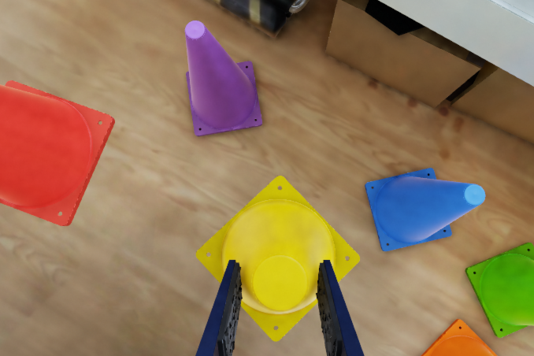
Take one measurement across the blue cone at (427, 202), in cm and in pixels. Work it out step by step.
Real size ≈ 12.8 cm
Edges: (420, 170), (436, 239)
Size in the image = √((436 − 420)² + (239 − 170)²) = 71 px
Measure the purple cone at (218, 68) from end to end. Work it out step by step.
Real size ≈ 16.5 cm
Edges: (213, 35), (229, 131)
Size in the image = √((229 − 213)² + (131 − 35)²) = 97 px
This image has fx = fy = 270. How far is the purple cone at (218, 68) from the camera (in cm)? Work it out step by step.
Depth = focal length × real size / size in the image = 270 × 16.5 / 97 = 45.9 cm
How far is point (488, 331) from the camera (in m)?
0.474
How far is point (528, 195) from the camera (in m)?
0.493
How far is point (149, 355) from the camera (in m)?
0.478
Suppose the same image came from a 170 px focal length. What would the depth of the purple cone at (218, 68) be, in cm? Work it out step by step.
Depth = focal length × real size / size in the image = 170 × 16.5 / 97 = 28.9 cm
